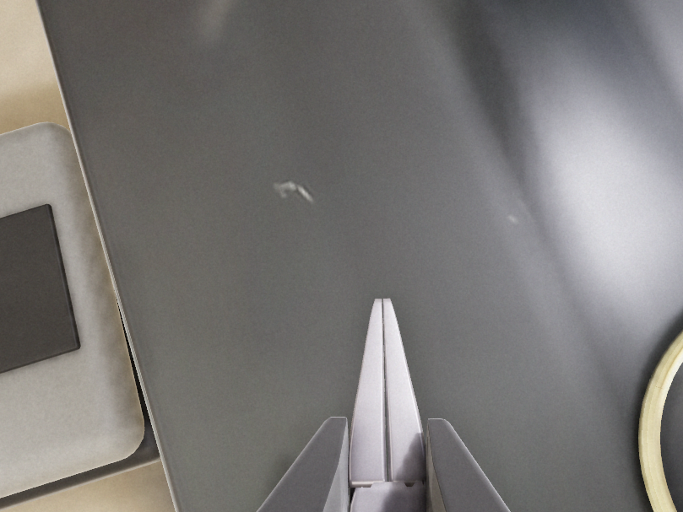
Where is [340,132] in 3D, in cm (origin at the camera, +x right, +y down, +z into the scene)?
(0.0, -3.3, 19.4)

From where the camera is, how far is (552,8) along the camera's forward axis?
0.659ft

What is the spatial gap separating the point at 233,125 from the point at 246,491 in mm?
95

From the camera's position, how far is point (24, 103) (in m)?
1.21

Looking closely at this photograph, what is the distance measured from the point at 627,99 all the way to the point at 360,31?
0.243 ft

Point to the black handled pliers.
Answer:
(399, 511)

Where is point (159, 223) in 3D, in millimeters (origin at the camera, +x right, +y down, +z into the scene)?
(-48, -8, 190)

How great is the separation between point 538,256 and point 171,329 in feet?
0.31

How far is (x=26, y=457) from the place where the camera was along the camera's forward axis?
85.2cm

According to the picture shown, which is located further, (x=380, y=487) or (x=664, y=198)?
(x=664, y=198)

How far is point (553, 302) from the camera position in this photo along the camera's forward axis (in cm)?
17.7

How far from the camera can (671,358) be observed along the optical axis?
16.6 centimetres

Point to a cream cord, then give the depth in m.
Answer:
(645, 435), 0.162 m

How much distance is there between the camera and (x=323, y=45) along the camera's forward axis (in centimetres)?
20.2

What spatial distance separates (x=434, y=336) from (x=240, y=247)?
0.179 feet

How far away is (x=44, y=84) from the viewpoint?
1218 millimetres

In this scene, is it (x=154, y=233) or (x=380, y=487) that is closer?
(x=380, y=487)

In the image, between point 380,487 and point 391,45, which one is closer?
point 380,487

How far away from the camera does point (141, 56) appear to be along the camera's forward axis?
20.5 centimetres
